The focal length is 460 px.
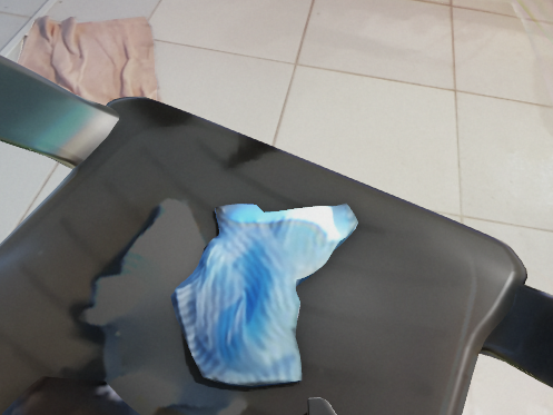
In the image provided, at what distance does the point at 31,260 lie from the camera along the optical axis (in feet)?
1.208

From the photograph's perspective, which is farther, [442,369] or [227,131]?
[227,131]

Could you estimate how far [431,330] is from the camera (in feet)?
1.152

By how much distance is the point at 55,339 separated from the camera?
0.347 meters

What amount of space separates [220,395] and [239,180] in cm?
18.8

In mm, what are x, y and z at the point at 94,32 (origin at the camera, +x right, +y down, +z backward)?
(-461, -440, -1251)

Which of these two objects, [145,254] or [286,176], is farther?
[286,176]

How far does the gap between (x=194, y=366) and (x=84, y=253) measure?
12.3 centimetres

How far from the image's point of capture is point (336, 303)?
1.201 feet

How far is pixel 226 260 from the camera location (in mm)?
354

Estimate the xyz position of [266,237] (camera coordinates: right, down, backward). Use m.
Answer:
(-0.008, 0.025, -0.369)

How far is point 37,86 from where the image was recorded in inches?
16.06

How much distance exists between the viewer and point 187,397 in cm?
33.1

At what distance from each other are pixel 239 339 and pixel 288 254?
0.078 meters

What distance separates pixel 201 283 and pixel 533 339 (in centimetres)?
24.8

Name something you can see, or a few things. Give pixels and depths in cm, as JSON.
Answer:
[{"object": "blue striped cloth", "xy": [237, 273], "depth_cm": 34.9}]

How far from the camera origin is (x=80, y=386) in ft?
1.039

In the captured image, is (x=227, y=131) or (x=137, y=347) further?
(x=227, y=131)
